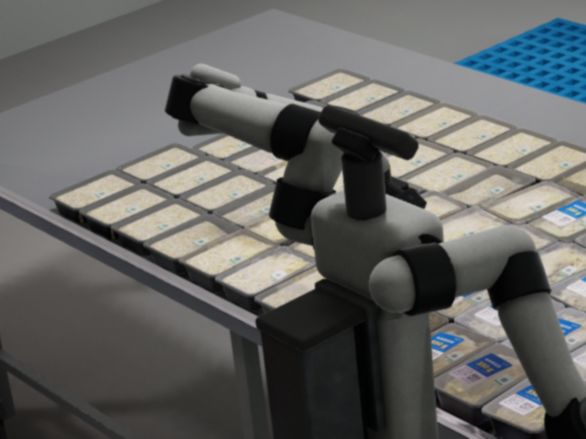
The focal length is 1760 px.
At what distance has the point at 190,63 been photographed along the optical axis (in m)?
4.71

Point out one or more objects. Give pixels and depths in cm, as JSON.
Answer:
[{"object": "bean sprout box", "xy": [171, 243], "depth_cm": 365.4}]

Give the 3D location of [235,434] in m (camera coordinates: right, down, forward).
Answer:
(-0.148, 0.556, 4.529)

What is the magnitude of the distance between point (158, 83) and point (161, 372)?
81.6 cm

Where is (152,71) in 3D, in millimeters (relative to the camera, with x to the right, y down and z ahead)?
(-375, -395, 4688)

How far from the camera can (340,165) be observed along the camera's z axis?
2667 mm

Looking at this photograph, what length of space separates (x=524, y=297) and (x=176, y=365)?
248.8 centimetres

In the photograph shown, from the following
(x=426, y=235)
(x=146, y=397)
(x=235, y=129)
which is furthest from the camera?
(x=146, y=397)

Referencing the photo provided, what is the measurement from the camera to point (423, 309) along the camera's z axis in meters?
2.46

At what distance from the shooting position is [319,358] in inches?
99.78

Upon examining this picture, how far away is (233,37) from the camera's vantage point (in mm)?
4857

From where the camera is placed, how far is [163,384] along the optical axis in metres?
4.79

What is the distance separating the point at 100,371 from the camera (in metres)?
4.88

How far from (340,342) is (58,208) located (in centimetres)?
152.4

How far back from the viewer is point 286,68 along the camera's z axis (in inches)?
181.59

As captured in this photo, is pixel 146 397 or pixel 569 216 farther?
pixel 146 397

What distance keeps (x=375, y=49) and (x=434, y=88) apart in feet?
1.09

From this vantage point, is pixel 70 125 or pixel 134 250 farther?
pixel 70 125
